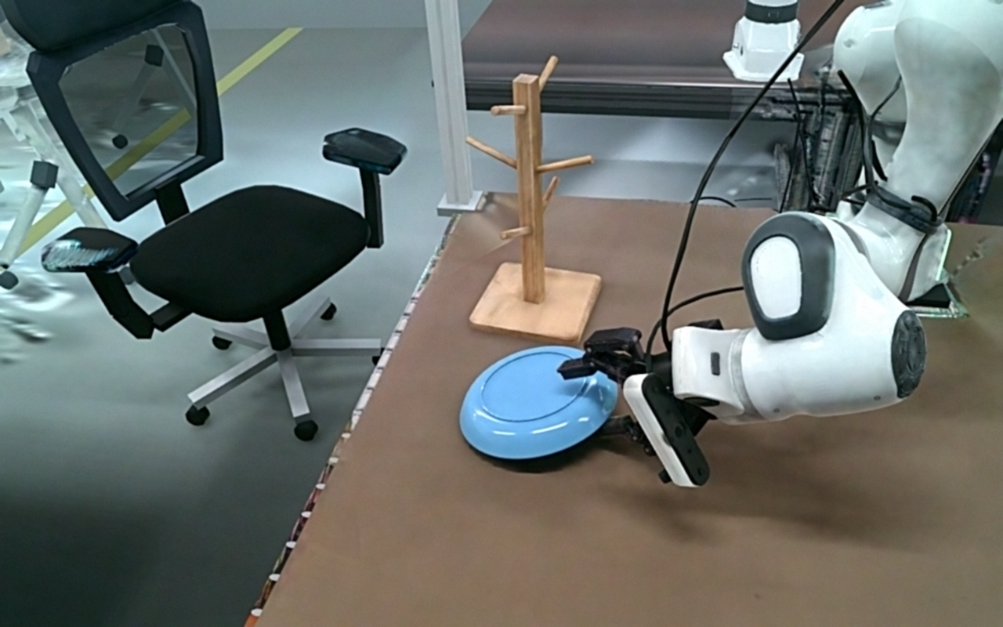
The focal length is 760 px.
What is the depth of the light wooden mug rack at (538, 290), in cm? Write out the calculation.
Physical size: about 35.3 cm
Opposite edges: (530, 75), (536, 340)
Size in pixels = sqrt((536 - 530)^2 + (340 - 75)^2) = 265 px
Depth = focal length * physical size / size in pixels = 760 * 35.3 / 265 = 101.2 cm
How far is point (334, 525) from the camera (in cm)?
82.6
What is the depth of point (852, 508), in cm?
81.0
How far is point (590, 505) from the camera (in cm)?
83.0
